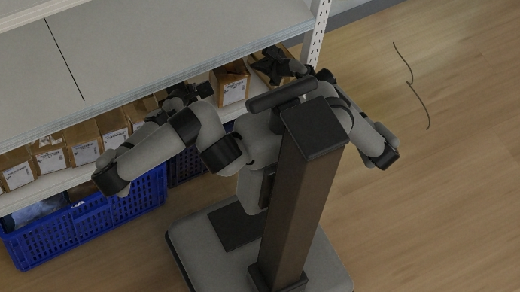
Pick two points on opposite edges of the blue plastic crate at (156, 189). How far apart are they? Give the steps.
Actual span ≈ 58.3 cm
Edge pixels: (5, 247), (167, 191)
Span in pixels = √((167 - 5)² + (247 - 191)²) = 171 px
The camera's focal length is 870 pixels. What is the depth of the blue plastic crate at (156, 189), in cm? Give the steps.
Distance from the camera = focal length × actual span / span in pixels = 870 × 58.3 / 171 = 296.6 cm
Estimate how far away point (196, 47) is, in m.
2.439
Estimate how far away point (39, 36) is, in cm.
243.4
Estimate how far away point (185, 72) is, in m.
2.406
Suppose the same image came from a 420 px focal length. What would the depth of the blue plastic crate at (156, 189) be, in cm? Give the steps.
Distance from the camera = focal length × actual span / span in pixels = 420 × 58.3 / 171 = 143.2 cm
